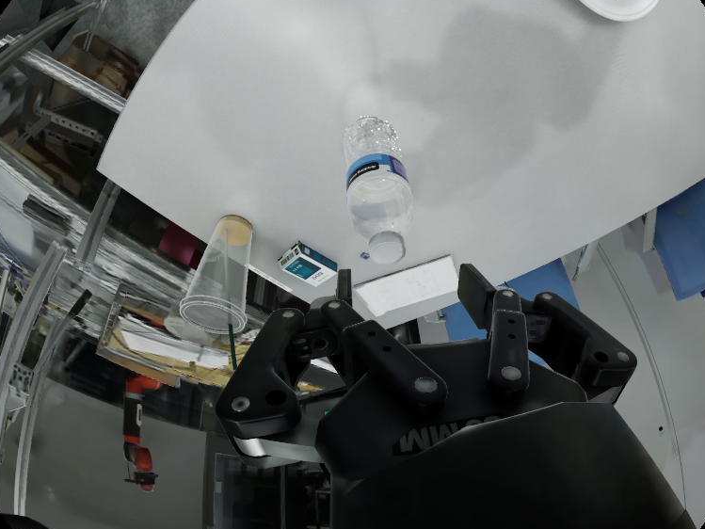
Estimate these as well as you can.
the white rectangular slab near column 429, row 285 camera range - 62.8 cm
depth reading for the plastic cup near column 232, row 264 - 39.5 cm
distance camera to pixel column 449, row 281 - 61.9 cm
the clear water bottle near column 376, row 169 to pixel column 323, row 451 depth separation - 19.1 cm
farther object (pixel column 352, row 367 | pixel column 689, row 232) - pixel column 689, row 232
